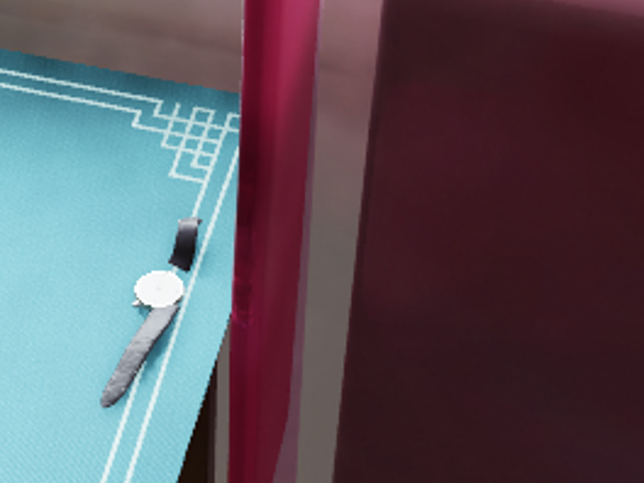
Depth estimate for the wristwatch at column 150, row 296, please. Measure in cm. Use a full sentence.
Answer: The camera sees the wristwatch at column 150, row 296 at a depth of 130 cm.
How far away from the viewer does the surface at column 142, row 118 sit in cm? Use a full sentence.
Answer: In this image, the depth of the surface at column 142, row 118 is roughly 143 cm.
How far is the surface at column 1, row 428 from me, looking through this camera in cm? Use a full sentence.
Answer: The photo places the surface at column 1, row 428 at a depth of 123 cm.
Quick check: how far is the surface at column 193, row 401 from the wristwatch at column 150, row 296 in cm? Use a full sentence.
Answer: The straight-line distance between the surface at column 193, row 401 and the wristwatch at column 150, row 296 is 9 cm.
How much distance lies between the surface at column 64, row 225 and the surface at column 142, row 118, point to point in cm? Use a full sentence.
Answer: The distance from the surface at column 64, row 225 to the surface at column 142, row 118 is 12 cm.
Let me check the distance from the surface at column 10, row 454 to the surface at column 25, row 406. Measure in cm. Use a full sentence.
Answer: The surface at column 25, row 406 lies at a distance from the surface at column 10, row 454 of about 4 cm.
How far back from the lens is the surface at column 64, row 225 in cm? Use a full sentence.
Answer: The photo places the surface at column 64, row 225 at a depth of 135 cm.
